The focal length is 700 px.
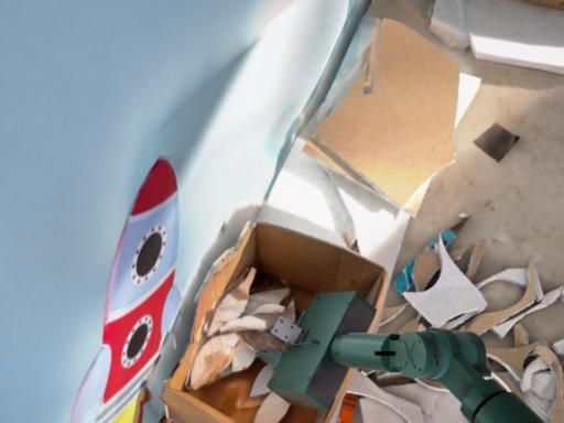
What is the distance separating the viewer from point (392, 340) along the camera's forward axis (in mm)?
801

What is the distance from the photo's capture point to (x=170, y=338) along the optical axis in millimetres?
981

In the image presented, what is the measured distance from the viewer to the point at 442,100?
4.182 ft

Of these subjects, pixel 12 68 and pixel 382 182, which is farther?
pixel 382 182

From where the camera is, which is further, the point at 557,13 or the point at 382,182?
the point at 557,13

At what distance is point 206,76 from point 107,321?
30.8 cm

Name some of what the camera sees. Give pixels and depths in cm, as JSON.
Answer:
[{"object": "long curved white offcut", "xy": [360, 387], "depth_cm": 104.3}, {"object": "foam scrap", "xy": [553, 415], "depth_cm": 102.6}]

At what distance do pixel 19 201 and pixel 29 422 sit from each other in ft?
0.799

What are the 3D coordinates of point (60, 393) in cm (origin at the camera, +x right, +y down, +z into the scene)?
(-22.7, 18.7, 71.7)

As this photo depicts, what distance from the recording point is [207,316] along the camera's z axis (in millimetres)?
1066

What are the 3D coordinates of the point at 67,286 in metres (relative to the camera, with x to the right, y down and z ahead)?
(-0.205, 0.072, 0.670)

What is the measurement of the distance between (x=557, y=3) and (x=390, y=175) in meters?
0.568

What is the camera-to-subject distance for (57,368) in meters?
0.697

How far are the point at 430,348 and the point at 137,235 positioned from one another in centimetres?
34.3

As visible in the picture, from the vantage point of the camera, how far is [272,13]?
0.997m

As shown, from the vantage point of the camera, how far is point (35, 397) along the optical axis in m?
0.672

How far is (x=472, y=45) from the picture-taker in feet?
4.566

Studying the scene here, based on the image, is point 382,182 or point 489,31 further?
point 489,31
